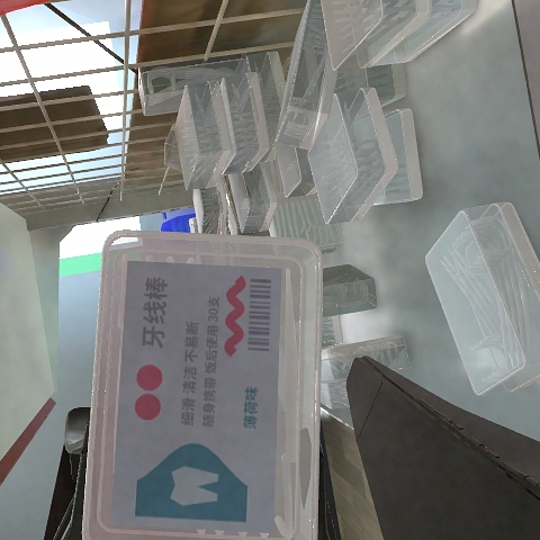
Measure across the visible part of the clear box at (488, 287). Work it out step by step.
Actual span ≈ 8.5 cm
Opposite edges: (456, 216), (532, 383)
Span in the image = √((532 - 456)² + (383 - 216)²) = 183 px
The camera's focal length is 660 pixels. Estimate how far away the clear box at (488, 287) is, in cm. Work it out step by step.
Depth = focal length × actual span / span in the image = 660 × 8.5 / 183 = 30.7 cm
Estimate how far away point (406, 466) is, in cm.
11.6
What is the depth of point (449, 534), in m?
0.101
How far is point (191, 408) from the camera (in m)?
0.162
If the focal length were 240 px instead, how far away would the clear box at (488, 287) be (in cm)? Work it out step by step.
Depth = focal length × actual span / span in the image = 240 × 8.5 / 183 = 11.1 cm
